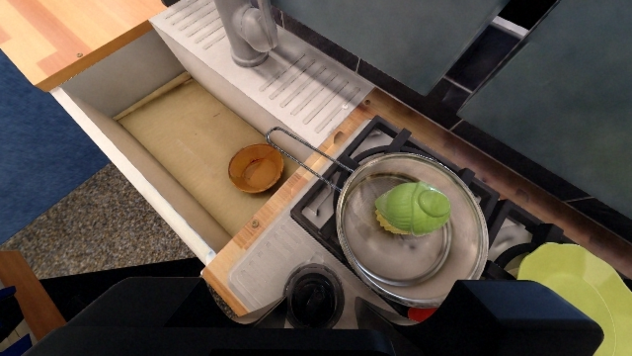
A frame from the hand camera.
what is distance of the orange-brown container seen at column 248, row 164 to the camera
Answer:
11.6 inches
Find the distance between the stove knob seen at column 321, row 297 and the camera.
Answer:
5.1 inches
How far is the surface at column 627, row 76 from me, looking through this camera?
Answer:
3.5 inches
